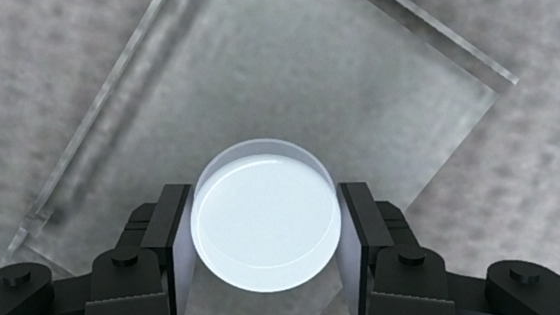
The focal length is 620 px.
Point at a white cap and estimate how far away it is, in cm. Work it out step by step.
Location: (256, 195)
Opposite edges: (266, 139), (266, 291)
Span in pixels = 291 - 139 = 152 px
True span ≈ 3.8 cm
Depth = focal length · true span / span in pixels = 620 · 3.8 / 152 = 15.5 cm
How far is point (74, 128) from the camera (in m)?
0.201
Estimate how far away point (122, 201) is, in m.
0.206
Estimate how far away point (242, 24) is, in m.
0.185
